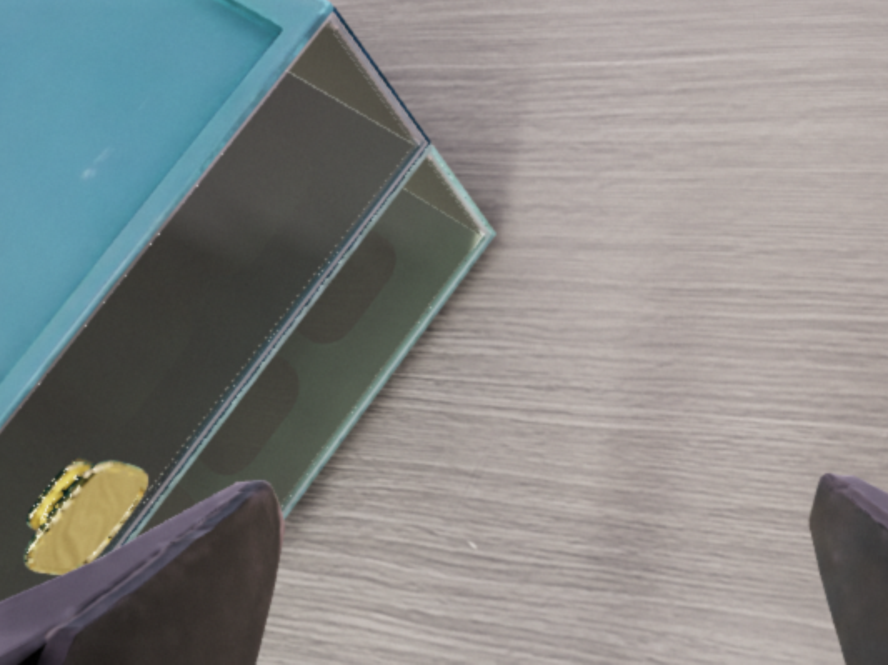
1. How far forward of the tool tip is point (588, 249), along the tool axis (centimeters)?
22.2 centimeters.
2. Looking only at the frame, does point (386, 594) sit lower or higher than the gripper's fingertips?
Lower.
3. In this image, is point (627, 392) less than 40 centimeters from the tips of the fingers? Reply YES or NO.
YES.
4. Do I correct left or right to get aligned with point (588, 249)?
Right.
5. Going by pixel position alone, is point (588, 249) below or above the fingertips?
Above.
